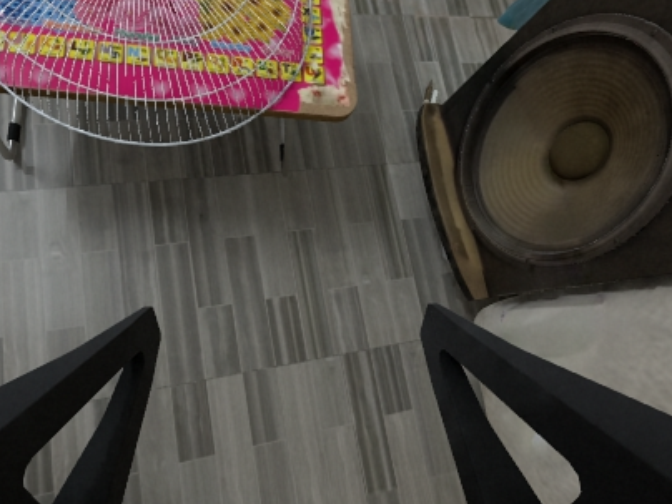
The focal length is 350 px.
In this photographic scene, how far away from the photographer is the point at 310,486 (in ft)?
2.060

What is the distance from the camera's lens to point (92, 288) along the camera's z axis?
0.562 metres

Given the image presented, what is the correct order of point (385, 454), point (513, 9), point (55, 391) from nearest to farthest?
point (55, 391) < point (385, 454) < point (513, 9)

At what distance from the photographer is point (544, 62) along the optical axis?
633 mm

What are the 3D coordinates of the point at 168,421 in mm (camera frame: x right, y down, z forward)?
(-304, 306, 561)

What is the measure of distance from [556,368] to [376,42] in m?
1.007

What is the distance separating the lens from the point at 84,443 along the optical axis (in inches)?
19.79

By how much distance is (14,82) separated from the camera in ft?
1.067

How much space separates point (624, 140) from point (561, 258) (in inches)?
6.86

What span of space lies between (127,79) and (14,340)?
1.583 feet

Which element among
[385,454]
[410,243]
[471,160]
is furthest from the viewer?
[410,243]

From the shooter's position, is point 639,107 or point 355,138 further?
point 355,138

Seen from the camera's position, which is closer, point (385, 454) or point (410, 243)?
point (385, 454)

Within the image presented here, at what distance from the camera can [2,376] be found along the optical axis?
47.8 centimetres

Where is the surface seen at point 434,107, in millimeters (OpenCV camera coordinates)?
(190, -302, 817)

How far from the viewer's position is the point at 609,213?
570 mm

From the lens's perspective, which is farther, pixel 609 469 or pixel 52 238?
pixel 52 238

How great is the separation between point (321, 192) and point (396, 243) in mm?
201

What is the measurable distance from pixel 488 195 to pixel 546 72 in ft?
0.684

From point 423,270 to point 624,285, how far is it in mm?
324

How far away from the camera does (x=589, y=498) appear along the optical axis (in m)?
0.062

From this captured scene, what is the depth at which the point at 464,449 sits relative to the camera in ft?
0.320

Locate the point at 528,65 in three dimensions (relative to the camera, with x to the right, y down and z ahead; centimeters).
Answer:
(29.0, -29.5, 65.5)
